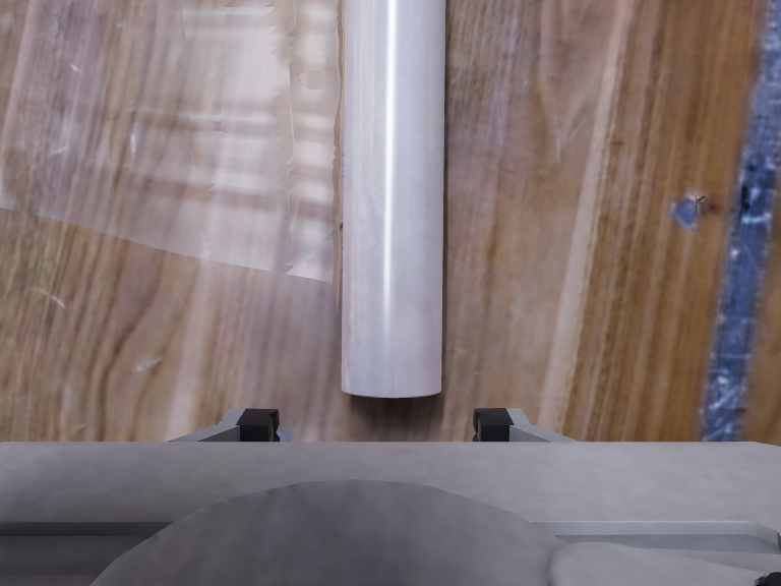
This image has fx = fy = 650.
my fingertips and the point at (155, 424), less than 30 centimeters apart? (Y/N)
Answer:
Y
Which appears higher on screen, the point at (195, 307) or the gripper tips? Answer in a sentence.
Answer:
In the photo, the point at (195, 307) appears higher than the gripper tips.
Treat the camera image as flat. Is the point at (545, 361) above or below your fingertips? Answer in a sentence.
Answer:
In the camera image, the point at (545, 361) is above the fingertips.
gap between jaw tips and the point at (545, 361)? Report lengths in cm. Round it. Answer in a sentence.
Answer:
The point at (545, 361) is located 14 centimeters from the end effector's fingertips.
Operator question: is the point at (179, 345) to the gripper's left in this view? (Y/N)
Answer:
Y
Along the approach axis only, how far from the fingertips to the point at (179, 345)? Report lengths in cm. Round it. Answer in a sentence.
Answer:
Measured along the approach axis, the fingertips are short of the point at (179, 345) by 11 centimeters.
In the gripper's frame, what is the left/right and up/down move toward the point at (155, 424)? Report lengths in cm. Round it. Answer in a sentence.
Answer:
The in-plane displacement from the gripper axis to the point at (155, 424) amounts to 11 centimeters left and 4 centimeters down.
